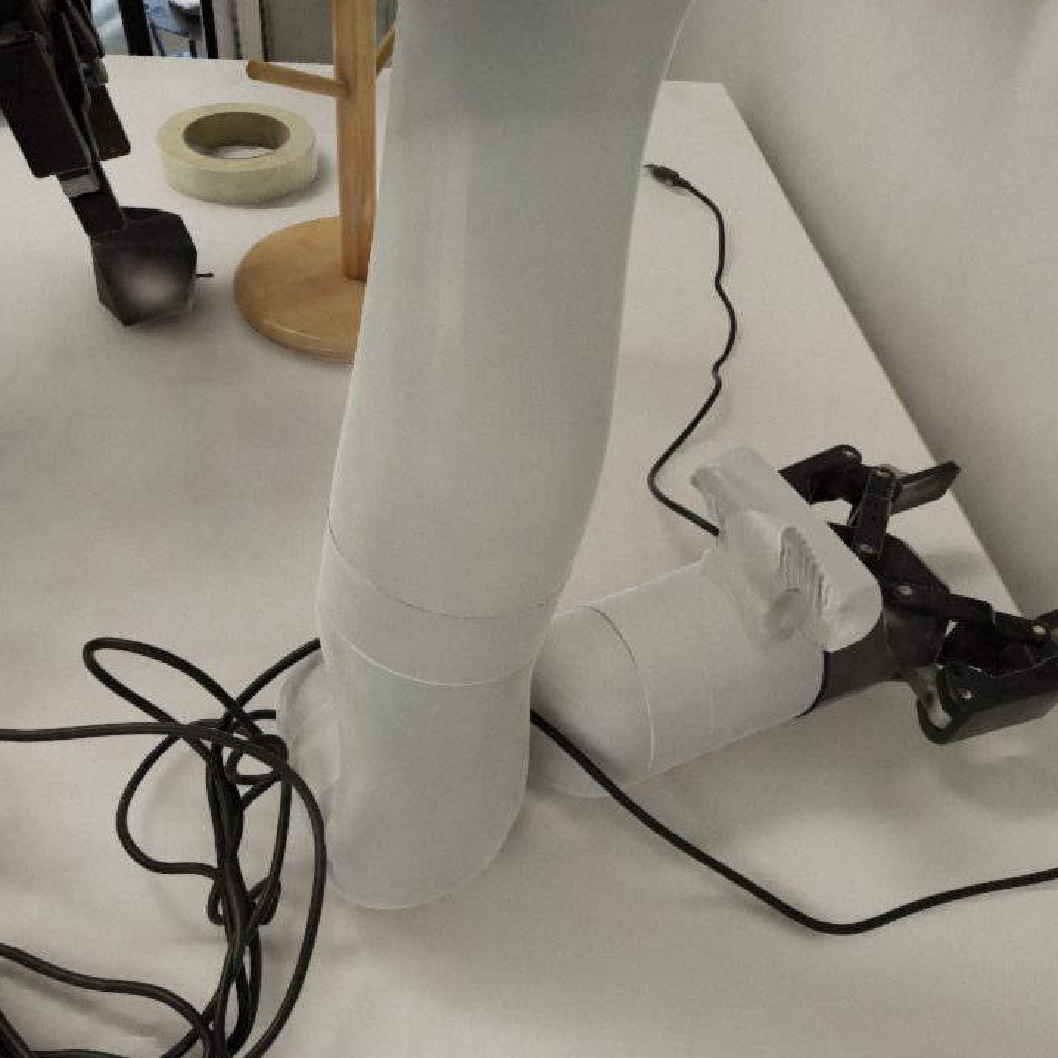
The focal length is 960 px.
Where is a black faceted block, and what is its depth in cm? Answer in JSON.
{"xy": [161, 277], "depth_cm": 56.2}
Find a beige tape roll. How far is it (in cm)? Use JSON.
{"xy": [230, 186], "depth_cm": 68.2}
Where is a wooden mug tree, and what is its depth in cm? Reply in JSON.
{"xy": [293, 265], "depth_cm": 61.9}
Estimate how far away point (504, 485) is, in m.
0.227
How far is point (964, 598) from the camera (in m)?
0.404
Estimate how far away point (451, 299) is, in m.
0.213
